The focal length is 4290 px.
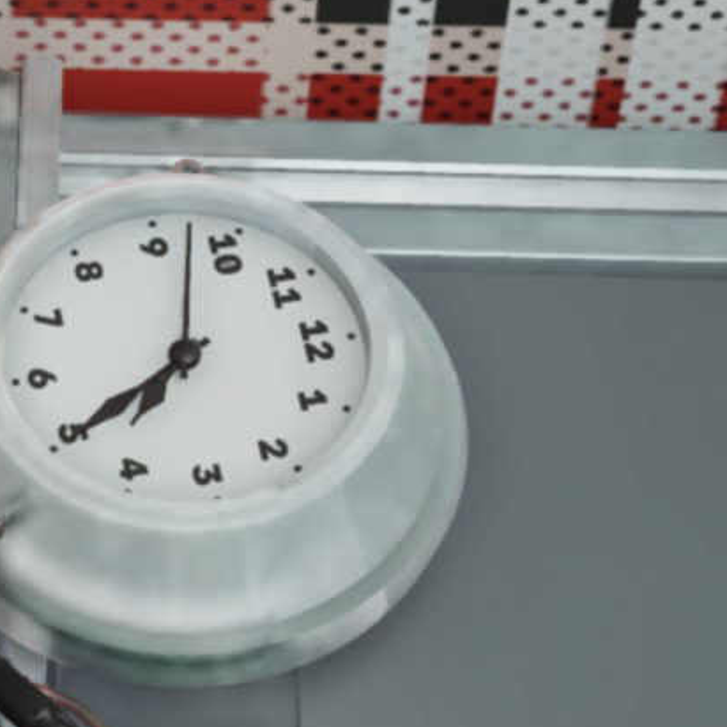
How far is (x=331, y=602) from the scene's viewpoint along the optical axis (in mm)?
1023

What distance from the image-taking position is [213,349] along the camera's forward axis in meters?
1.036

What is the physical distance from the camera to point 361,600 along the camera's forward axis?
1025 millimetres

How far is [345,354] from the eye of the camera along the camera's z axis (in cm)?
103.8

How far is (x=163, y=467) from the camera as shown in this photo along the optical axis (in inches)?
39.95

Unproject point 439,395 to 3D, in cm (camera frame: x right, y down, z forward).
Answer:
(1.9, 0.8, 105.9)

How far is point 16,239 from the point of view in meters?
1.042

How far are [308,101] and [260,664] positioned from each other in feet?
0.683

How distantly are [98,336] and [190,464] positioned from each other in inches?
1.68

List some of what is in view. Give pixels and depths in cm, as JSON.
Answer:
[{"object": "white clock", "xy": [163, 414], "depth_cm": 102.4}]

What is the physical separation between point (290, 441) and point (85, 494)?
0.054 meters

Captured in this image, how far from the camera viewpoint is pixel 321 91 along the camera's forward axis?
116.6cm

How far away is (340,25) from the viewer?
3.750 ft

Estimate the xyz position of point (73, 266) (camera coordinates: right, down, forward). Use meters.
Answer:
(-0.071, -0.024, 1.047)
